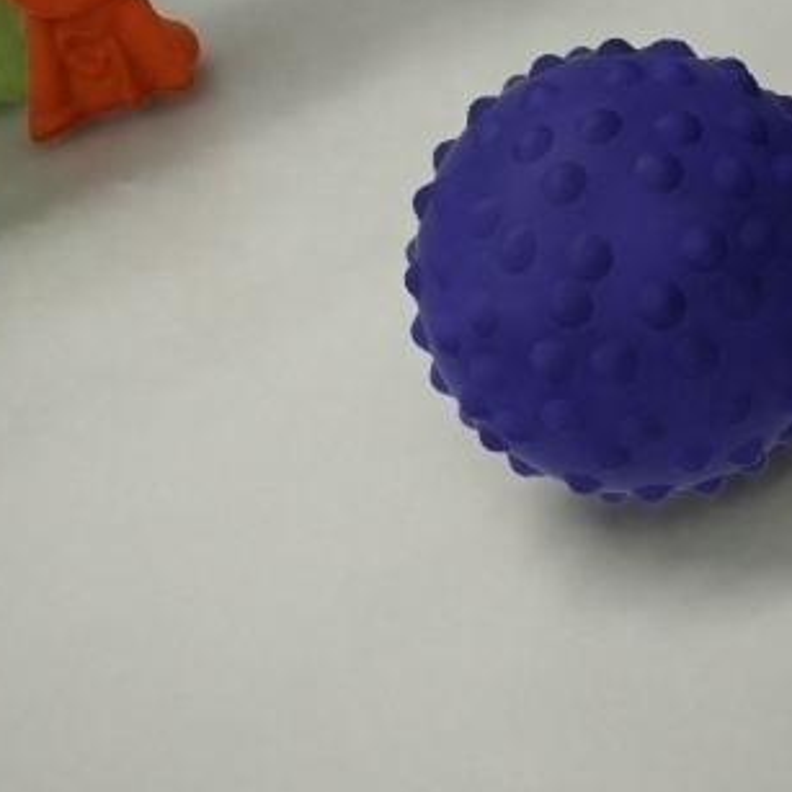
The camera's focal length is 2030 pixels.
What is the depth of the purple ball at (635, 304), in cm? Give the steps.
True span: about 7.9 cm
Opposite edges: (635, 49), (635, 495)
Apparent span = 495 - 49 = 446 px
Depth = focal length * true span / apparent span = 2030 * 7.9 / 446 = 36.0 cm
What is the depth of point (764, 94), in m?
0.367
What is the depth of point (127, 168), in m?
0.661
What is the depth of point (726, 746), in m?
0.325
